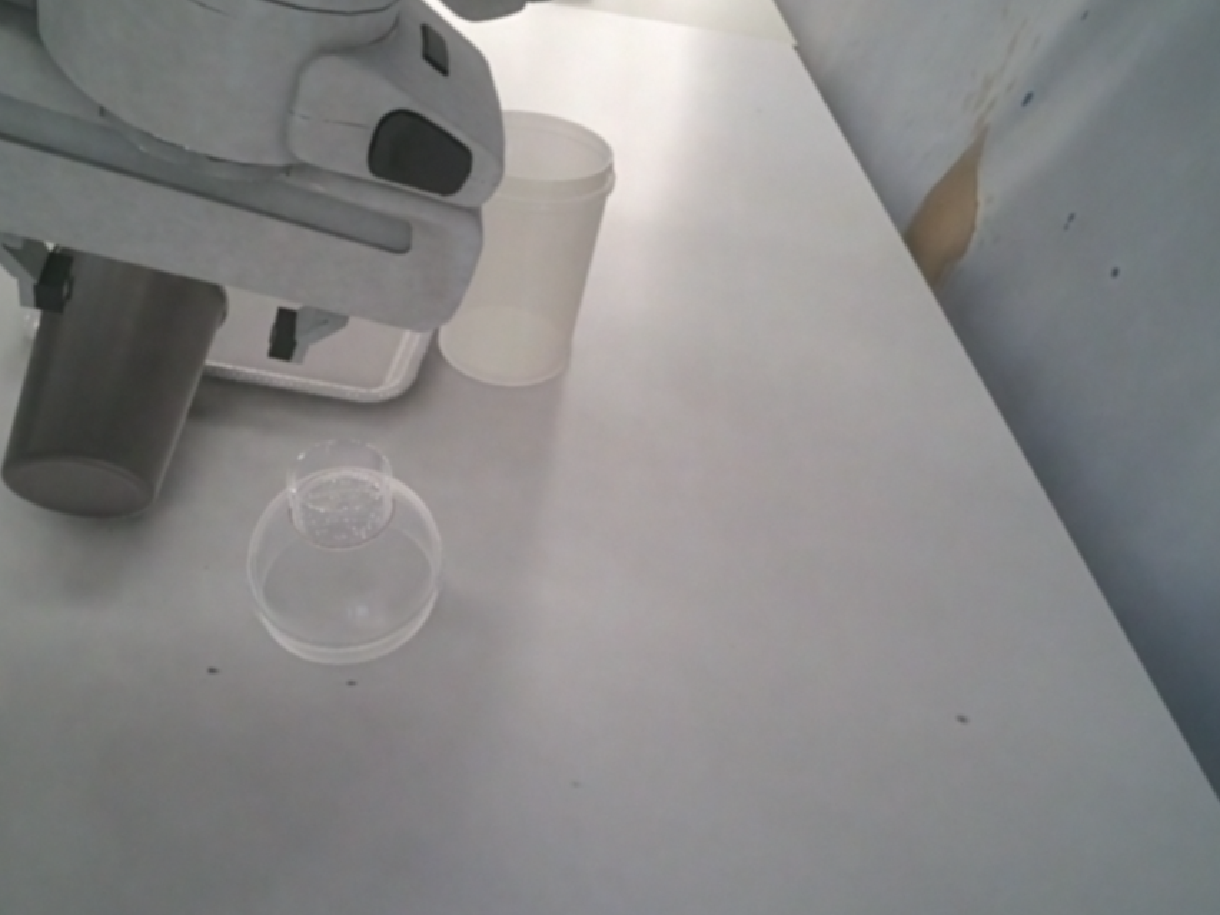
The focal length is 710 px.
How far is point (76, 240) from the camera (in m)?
0.238
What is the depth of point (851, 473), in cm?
43.7
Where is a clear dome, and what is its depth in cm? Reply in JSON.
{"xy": [326, 588], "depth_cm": 28.3}
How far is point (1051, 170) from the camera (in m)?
0.564
